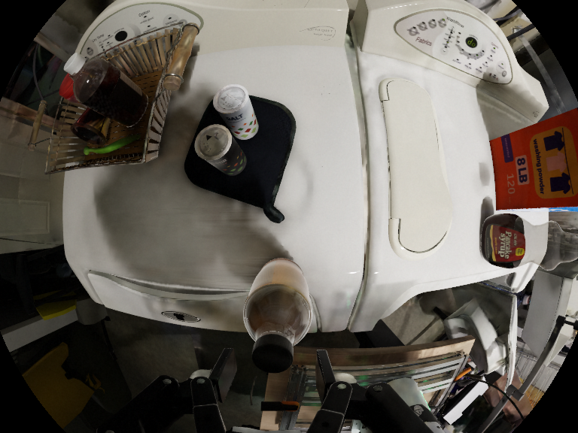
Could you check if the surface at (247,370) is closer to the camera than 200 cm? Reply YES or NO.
YES
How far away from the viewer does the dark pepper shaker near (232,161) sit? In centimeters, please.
24
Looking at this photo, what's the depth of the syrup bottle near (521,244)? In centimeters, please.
20
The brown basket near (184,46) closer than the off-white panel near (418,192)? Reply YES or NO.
YES
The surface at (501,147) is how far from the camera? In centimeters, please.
27
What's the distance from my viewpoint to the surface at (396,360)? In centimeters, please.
39
